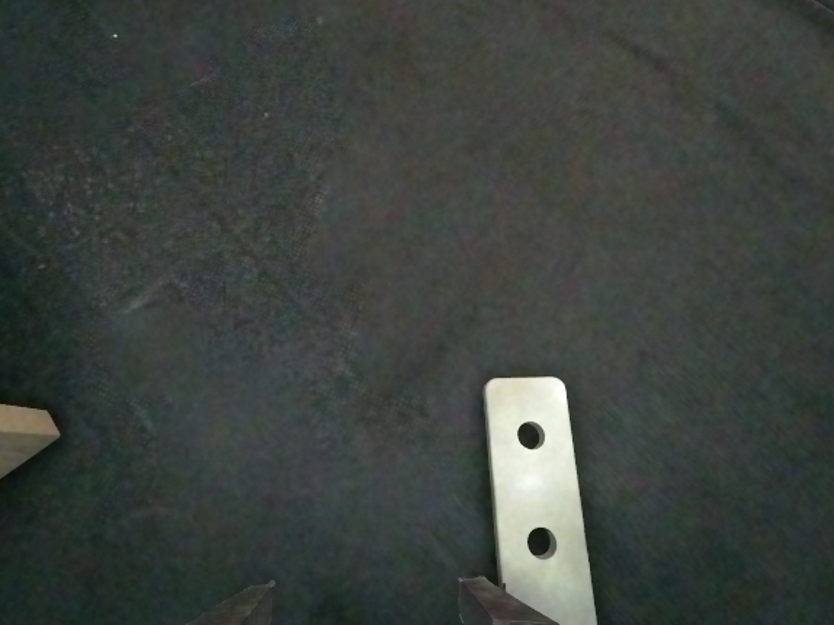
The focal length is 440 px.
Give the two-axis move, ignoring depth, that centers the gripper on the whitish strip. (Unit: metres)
Right by 0.062 m / up by 0.012 m.

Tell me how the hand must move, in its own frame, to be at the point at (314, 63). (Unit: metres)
Left by 0.030 m / up by 0.190 m / forward by 0.131 m.

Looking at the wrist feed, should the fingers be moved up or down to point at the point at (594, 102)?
Up.

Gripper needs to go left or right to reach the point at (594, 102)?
Right.

